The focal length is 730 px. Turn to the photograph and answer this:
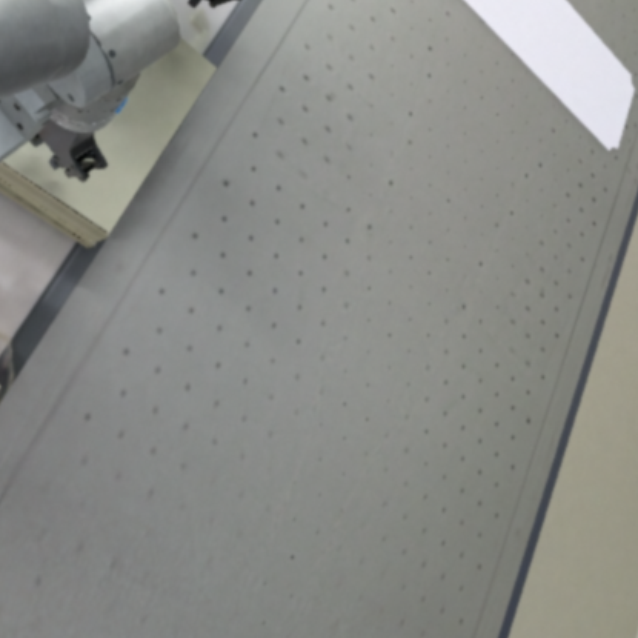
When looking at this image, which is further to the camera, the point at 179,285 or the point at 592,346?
the point at 592,346

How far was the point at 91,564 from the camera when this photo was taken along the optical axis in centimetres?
75.8

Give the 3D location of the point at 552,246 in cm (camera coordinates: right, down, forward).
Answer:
(39.2, -12.1, 120.0)

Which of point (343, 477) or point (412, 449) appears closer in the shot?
point (343, 477)

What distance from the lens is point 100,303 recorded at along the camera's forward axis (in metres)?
0.800

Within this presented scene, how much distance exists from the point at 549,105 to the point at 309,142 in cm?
51.0

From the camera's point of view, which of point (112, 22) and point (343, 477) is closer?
point (112, 22)

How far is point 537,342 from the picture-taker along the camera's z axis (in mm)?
1151

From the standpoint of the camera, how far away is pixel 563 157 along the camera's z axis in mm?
1244

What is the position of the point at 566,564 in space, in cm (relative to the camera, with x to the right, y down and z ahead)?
(39.6, 39.4, 112.7)

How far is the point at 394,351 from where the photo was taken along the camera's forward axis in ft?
3.271

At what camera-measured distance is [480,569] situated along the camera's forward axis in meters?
1.028

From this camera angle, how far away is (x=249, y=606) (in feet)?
2.755

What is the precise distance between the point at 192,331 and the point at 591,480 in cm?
73.3

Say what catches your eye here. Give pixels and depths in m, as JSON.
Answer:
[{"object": "white sheet", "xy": [509, 2], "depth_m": 1.215}]

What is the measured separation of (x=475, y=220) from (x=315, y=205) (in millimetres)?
288

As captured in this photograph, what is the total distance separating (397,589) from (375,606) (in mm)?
39

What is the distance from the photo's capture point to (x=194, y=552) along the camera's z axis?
2.674ft
